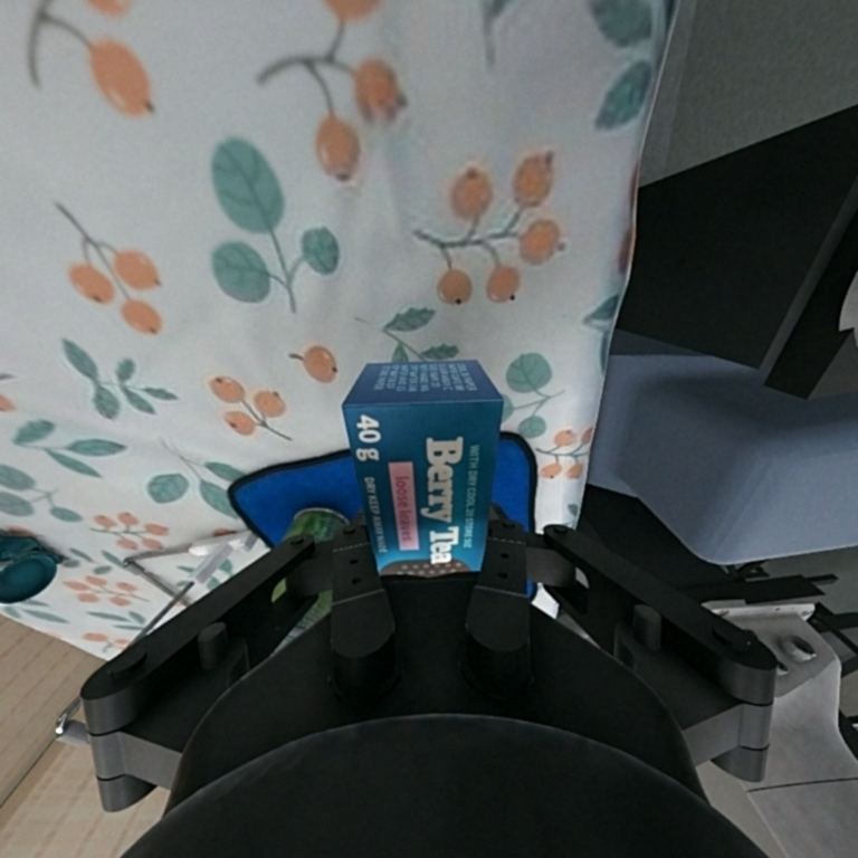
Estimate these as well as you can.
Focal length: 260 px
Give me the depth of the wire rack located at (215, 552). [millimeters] Roughly 245mm.
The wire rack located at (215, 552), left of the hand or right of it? Left.
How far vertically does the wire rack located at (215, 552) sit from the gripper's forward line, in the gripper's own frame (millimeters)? Down 79mm.
